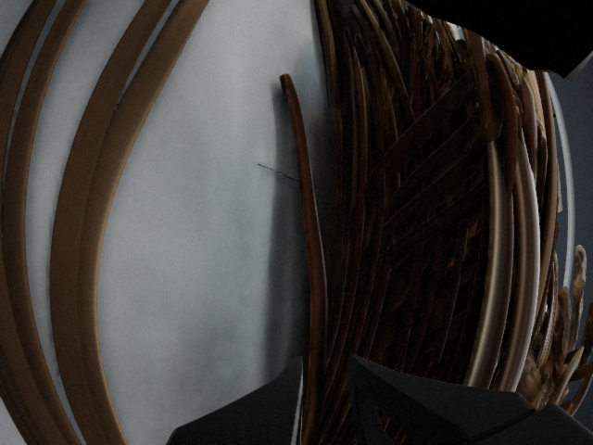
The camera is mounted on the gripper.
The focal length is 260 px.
Query: I'm wondering how far point [122, 286] is from the long brown strip at [317, 311]. [cm] Leave out the unit.
Result: 9.9
Query: What's the camera depth reading for the long brown strip at [317, 311], in cm? Leave out the unit.
Result: 12.2
Query: Kindly provide the distance between point [353, 397] and point [69, 144]. [cm] Leave out the unit.
Result: 17.4
